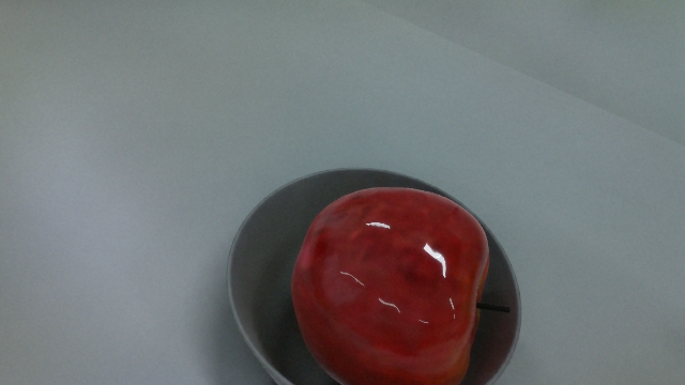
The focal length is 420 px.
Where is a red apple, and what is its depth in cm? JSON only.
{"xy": [398, 305], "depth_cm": 12.9}
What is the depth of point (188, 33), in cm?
39.0
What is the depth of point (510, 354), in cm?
14.9
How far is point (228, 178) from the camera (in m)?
0.26
